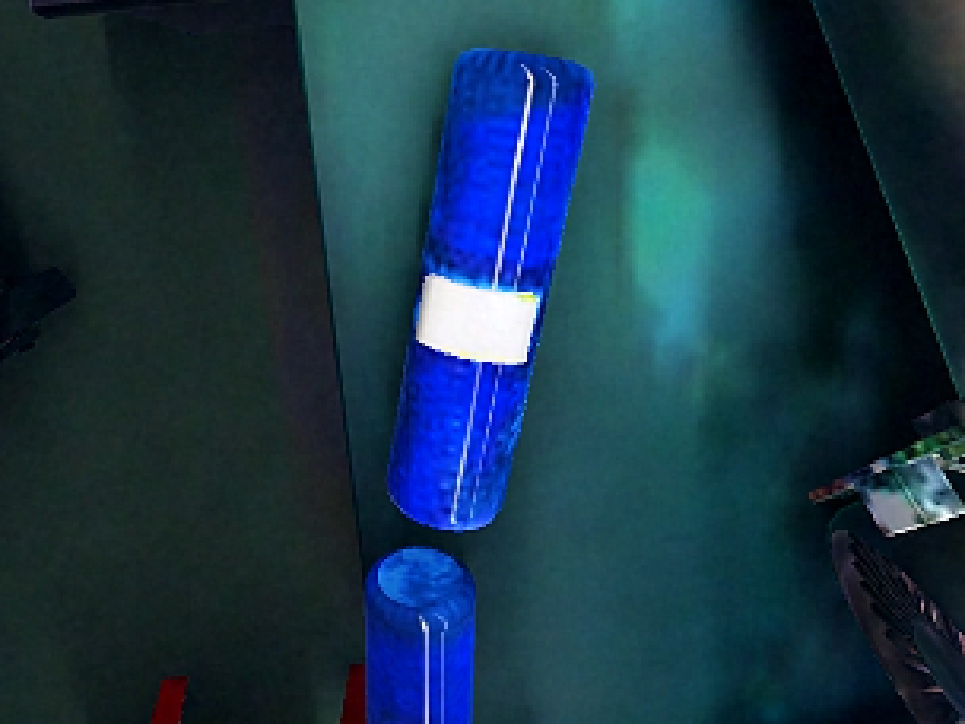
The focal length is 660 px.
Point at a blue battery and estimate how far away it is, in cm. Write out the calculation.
Position in the image: (487, 214)
Opposite edges: (434, 526), (528, 54)
Apparent size = sqrt((528 - 434)^2 + (526 - 54)^2) = 481 px
Real size ≈ 6.1 cm
Distance = focal length * real size / apparent size = 660 * 6.1 / 481 = 8.4 cm
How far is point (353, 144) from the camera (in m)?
0.094
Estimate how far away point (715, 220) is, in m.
0.097
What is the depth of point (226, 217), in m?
0.855
